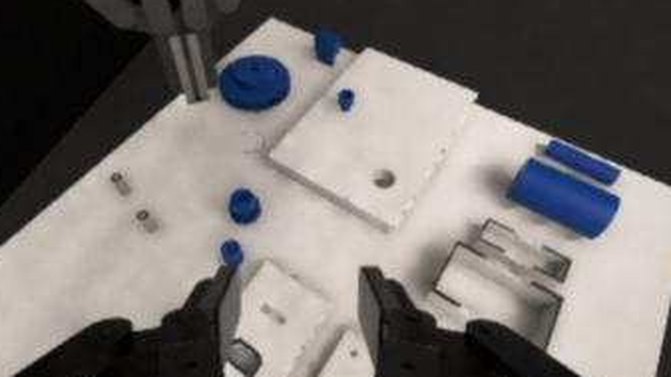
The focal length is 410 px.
Input: What advance is still needed to bring the fingertips level with the large blue cylinder at (x=582, y=202) (centimeters)? A rough figure will do.
Output: 11 cm
Input: What advance is still needed to bring the fingertips level with the spot at (x=18, y=328) (centimeters)? A rough figure will do.
Output: 9 cm
Input: What advance is still needed to bring the fingertips level with the large blue gear at (x=253, y=82) (centimeters)? A rough figure will do.
Output: 21 cm
Input: What advance is still needed to bring the fingertips level with the thin blue rod at (x=558, y=148) (centimeters)? A rough figure will do.
Output: 16 cm
Input: What advance is still needed to bring the fingertips level with the spot at (x=259, y=196) (centimeters)? A rough figure will do.
Output: 15 cm
Input: What is the lateral distance, with direction, from the gripper tips to the large blue cylinder at (x=582, y=202) (centimeters)? A rough figure will do.
Output: Right 18 cm
Input: Estimate how far the thin blue rod at (x=558, y=148) sits to the left or right of the gripper tips. I need it in centimeters. A rough figure will do.
Output: Right 19 cm
